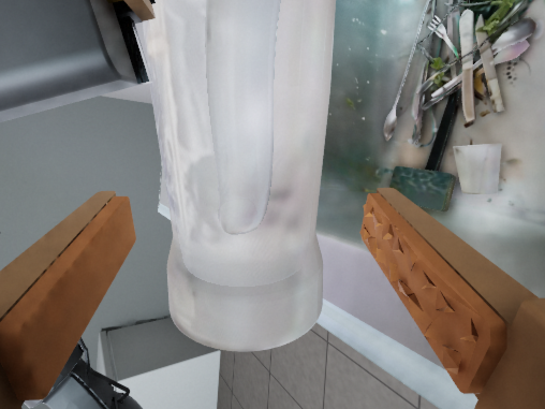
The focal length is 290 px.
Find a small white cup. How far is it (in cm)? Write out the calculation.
Pixel: (476, 172)
Edge pixels: (477, 145), (477, 194)
Apparent size = 194 − 145 = 49 px
Real size ≈ 7.5 cm
Depth = focal length × real size ÷ apparent size = 290 × 7.5 ÷ 49 = 44.4 cm
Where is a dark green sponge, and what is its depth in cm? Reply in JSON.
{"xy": [421, 181], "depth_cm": 52.8}
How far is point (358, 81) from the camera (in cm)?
56.3
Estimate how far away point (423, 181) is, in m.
0.525
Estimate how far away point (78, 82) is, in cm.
9.8
